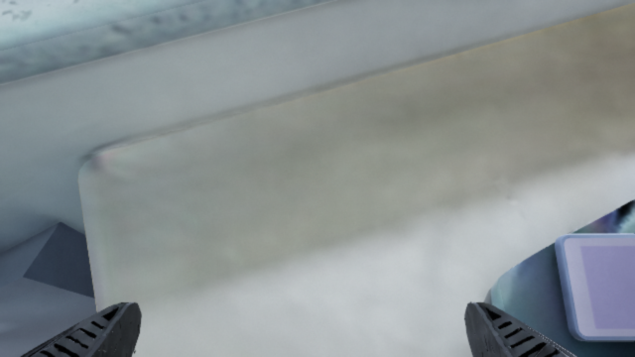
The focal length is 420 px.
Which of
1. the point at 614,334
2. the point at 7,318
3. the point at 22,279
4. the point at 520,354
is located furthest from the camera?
the point at 7,318

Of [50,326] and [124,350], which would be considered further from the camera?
[50,326]

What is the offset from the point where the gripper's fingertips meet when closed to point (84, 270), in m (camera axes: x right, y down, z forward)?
(-0.306, 0.094, 0.423)

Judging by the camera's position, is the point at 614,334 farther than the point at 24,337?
No

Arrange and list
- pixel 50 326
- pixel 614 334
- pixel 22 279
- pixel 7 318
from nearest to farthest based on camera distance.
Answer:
pixel 614 334 → pixel 22 279 → pixel 7 318 → pixel 50 326

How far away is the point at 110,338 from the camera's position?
10.5 cm

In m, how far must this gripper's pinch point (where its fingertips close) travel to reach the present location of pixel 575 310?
0.263

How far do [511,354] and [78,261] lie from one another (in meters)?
0.583

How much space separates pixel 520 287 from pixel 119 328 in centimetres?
30.0

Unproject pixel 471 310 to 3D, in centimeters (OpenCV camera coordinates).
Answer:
(4.3, 3.7, 11.7)

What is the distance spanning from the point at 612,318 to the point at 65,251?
0.574 meters

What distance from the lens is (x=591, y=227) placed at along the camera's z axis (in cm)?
33.3

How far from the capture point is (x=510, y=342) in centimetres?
10.1

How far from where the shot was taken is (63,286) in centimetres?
49.8

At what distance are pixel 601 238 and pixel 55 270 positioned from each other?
0.553m

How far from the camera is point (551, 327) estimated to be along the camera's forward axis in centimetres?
31.2

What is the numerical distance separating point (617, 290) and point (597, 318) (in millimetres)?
27

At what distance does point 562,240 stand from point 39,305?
0.578 meters

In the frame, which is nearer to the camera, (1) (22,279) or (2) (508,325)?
(2) (508,325)

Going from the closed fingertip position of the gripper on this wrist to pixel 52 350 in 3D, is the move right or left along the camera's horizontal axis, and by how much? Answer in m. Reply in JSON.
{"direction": "left", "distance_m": 0.058}

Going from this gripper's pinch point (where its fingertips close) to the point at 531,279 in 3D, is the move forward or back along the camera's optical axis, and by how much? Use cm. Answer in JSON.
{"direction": "forward", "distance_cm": 18.7}

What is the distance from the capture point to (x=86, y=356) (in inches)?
3.81

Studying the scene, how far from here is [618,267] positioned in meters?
0.313

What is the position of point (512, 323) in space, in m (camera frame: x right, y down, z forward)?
(0.050, 0.037, 0.107)

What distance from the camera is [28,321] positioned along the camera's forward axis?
563 mm

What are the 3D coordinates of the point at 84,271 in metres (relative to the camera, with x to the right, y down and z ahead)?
(-0.310, 0.123, 0.560)

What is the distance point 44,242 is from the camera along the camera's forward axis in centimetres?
49.5
